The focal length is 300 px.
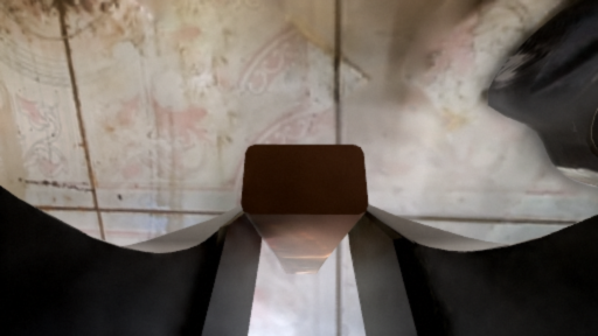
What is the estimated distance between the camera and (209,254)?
0.065 meters

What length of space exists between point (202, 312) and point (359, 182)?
0.052 m

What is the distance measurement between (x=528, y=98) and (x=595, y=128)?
0.280 feet

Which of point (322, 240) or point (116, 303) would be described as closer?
point (116, 303)

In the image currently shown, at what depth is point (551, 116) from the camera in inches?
9.29

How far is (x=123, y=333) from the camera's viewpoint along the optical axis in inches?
1.36

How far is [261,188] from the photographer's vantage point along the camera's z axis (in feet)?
0.283

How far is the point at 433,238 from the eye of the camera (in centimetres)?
6.1

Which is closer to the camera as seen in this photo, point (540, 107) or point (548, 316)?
point (548, 316)

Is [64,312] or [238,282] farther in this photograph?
[238,282]

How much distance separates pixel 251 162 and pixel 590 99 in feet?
0.889

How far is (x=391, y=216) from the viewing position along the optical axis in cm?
8.5

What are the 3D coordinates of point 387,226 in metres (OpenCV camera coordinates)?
(0.022, 0.015, 0.074)

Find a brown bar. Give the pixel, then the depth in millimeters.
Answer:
(315, 194), 85 millimeters

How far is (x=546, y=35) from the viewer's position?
0.240 m

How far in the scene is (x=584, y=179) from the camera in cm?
25.6

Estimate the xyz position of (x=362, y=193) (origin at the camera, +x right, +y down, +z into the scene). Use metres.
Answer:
(0.018, 0.007, 0.086)
